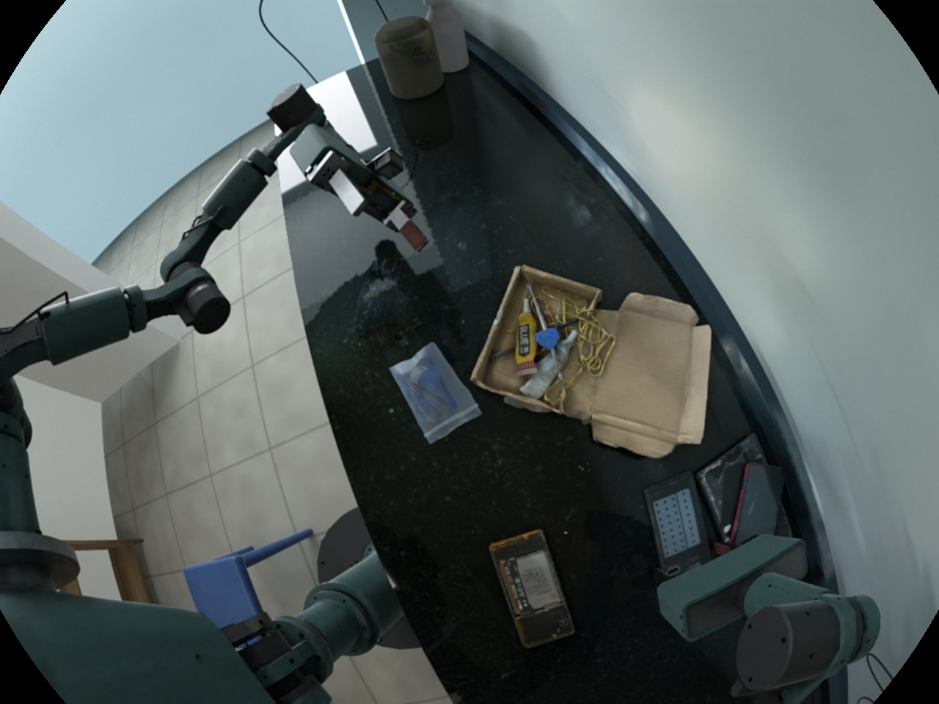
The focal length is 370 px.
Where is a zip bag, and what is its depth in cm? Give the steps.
Pixel: (444, 389)
Opposite edges: (413, 357), (456, 428)
Apparent size = √((456 − 413)² + (428 − 357)²) = 83 px
Actual size ≈ 11.3 cm
Depth = focal length × actual size / apparent size = 370 × 11.3 / 83 = 50.4 cm
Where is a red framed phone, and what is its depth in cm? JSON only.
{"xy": [763, 479], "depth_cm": 37.7}
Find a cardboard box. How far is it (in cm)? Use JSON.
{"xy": [668, 346], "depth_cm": 44.4}
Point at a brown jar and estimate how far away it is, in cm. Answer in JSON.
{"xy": [409, 77], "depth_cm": 65.0}
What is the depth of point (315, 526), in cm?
124.0
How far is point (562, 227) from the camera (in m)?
0.551
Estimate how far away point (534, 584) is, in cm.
39.5
